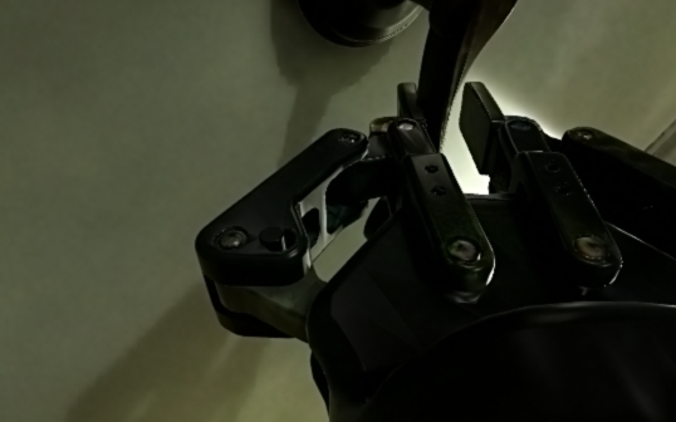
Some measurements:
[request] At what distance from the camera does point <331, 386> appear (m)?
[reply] 0.070 m
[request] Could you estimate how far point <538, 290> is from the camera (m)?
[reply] 0.076 m
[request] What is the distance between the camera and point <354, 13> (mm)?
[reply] 135 mm
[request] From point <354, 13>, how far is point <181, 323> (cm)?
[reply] 18.8 cm
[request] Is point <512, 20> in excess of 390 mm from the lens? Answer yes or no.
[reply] no
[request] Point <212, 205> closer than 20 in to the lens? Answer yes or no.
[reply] yes
